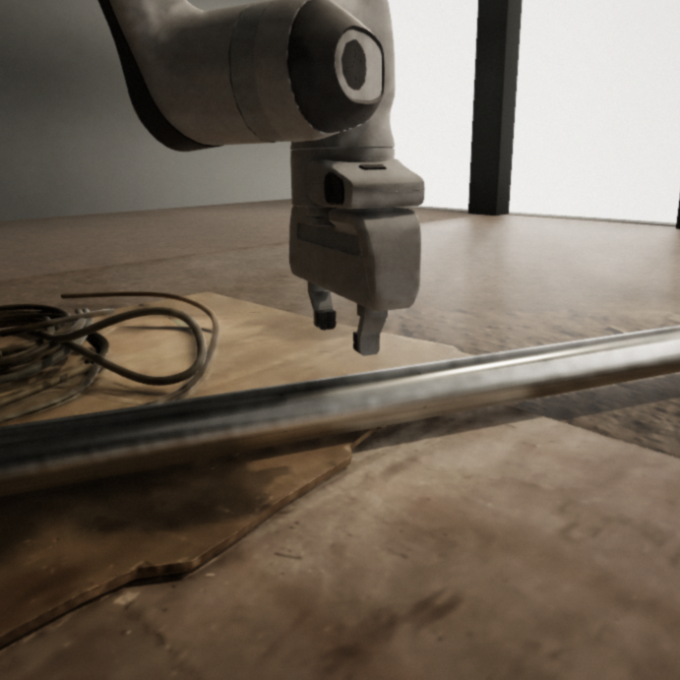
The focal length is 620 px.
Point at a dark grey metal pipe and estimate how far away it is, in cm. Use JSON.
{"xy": [47, 443], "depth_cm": 47.7}
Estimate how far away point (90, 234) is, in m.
2.209
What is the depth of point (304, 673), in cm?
32.9
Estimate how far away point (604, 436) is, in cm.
59.6
